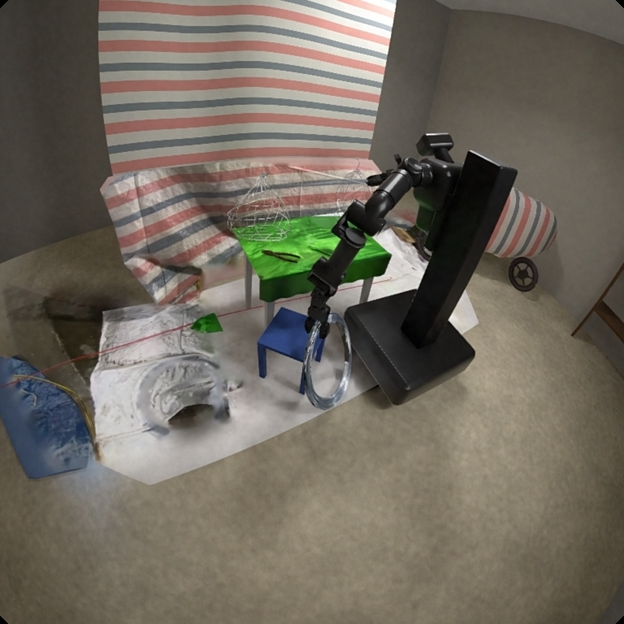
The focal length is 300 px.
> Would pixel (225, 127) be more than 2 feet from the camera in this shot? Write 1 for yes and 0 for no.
1
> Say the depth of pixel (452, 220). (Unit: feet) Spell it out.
three feet
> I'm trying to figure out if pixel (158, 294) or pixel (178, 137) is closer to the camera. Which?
pixel (178, 137)
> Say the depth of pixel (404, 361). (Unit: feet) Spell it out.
five feet
